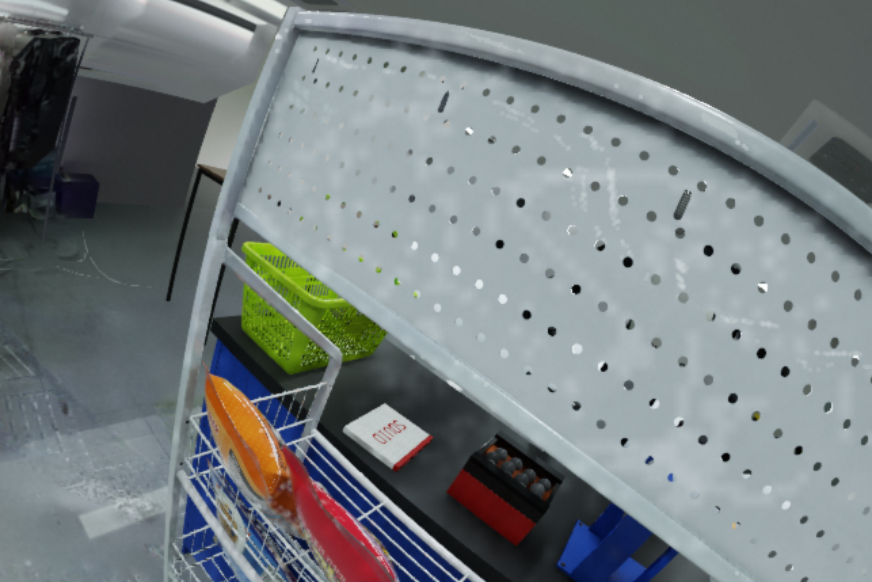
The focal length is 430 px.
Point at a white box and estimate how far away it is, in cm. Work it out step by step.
Location: (407, 437)
Opposite edges: (363, 416), (415, 455)
Size in pixels = √((415 − 363)² + (455 − 416)²) = 65 px
Actual size ≈ 11.8 cm
Depth = focal length × actual size / size in pixels = 430 × 11.8 / 65 = 78.1 cm
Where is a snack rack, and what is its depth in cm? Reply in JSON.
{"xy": [842, 228], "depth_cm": 10.9}
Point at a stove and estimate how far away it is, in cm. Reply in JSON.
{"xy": [491, 493], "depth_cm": 63.1}
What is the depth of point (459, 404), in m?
0.98
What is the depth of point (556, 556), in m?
0.62
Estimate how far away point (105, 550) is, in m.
1.05
